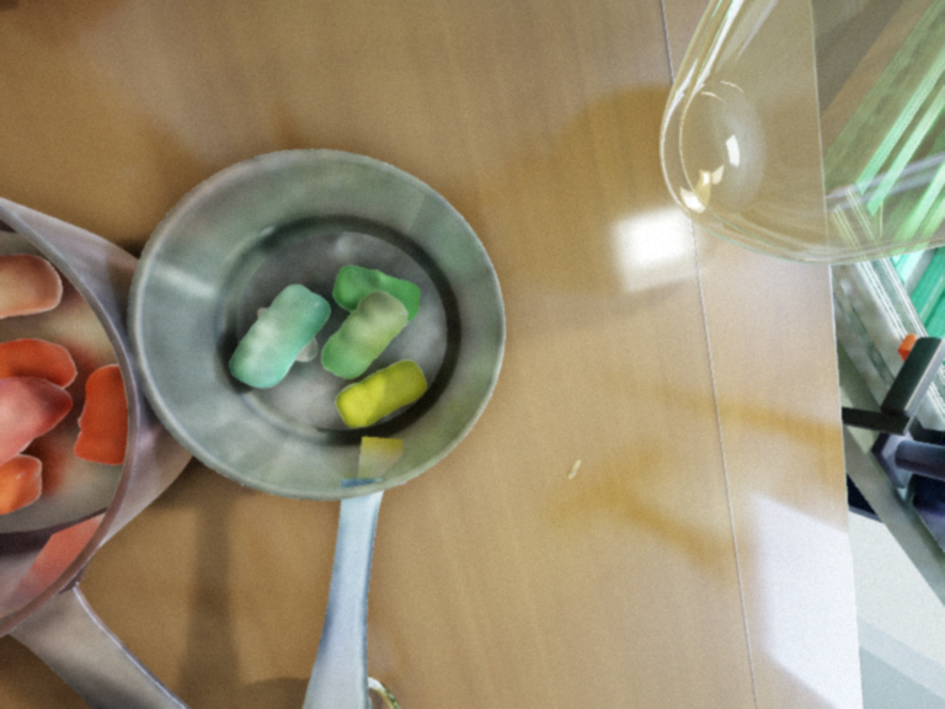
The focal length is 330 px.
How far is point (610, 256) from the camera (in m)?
0.111
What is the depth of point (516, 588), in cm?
10.9
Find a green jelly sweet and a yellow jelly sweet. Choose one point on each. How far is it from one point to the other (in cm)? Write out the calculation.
Green jelly sweet: pixel (289, 326), depth ≈ 7.2 cm
Yellow jelly sweet: pixel (366, 404), depth ≈ 8.0 cm
Offset in the image plane ≈ 2.3 cm
Depth offset = 8.0 - 7.2 = 0.8 cm
Distance = √(offset in the image plane² + depth offset²) = √(2.3² + 0.8²) = 2.4 cm
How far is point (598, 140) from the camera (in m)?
0.107
